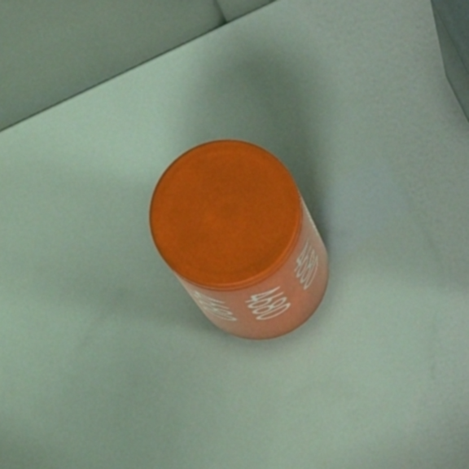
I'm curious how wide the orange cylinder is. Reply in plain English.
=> About 4.5 centimetres, judging by the image.
